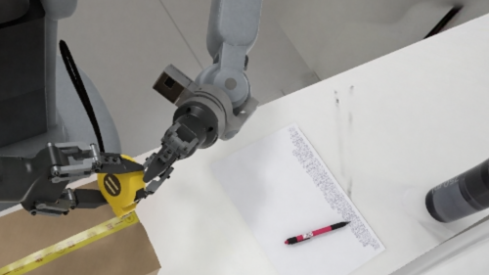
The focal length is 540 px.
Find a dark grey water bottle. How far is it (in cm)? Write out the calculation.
Pixel: (476, 196)
Opposite edges: (456, 176), (473, 214)
Size in the image = sqrt((473 - 456)^2 + (214 - 176)^2) = 42 px
Actual size: about 7.5 cm
Distance from the camera = focal length * actual size / size in the image = 540 * 7.5 / 42 = 96.4 cm
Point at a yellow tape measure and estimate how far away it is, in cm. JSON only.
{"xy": [126, 186], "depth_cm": 62.7}
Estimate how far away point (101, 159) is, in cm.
59.6
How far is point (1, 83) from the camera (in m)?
1.056
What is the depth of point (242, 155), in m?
1.036
